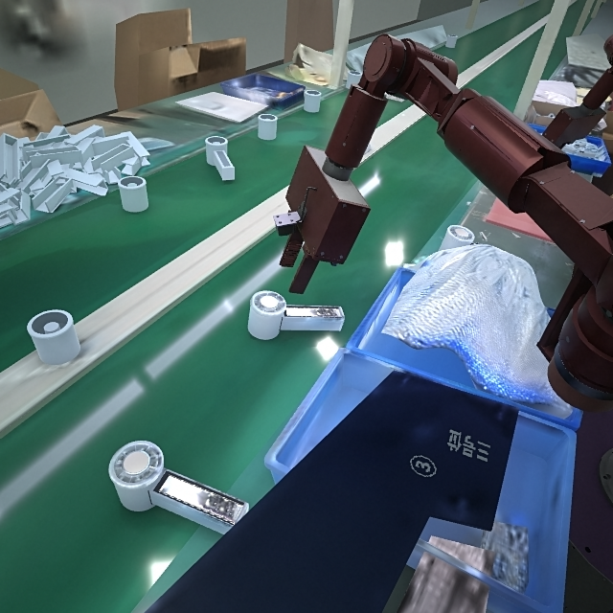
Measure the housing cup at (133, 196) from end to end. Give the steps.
Physical size: about 7.6 cm
Opposite edges: (131, 176), (135, 211)
Size in pixels = sqrt((135 - 131)^2 + (211 - 176)^2) = 35 px
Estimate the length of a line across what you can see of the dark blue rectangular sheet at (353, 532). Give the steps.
Physical size: about 14.1 cm
Opposite edges: (291, 469), (398, 578)
Size in pixels = sqrt((398 - 291)^2 + (578 - 469)^2) = 153 px
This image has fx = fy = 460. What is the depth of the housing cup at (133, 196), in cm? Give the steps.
Depth = focal length * physical size / size in pixels = 460 * 7.6 / 35 = 99.9 cm
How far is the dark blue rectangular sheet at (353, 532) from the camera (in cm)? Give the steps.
Depth = focal length * physical size / size in pixels = 460 * 14.1 / 153 = 42.4 cm
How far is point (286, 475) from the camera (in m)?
0.48
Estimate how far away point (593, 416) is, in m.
1.23
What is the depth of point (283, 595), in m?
0.40
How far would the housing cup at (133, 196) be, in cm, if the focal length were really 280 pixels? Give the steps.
Depth = focal length * physical size / size in pixels = 280 * 7.6 / 35 = 60.8 cm
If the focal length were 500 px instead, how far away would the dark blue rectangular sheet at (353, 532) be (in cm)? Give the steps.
Depth = focal length * physical size / size in pixels = 500 * 14.1 / 153 = 46.1 cm
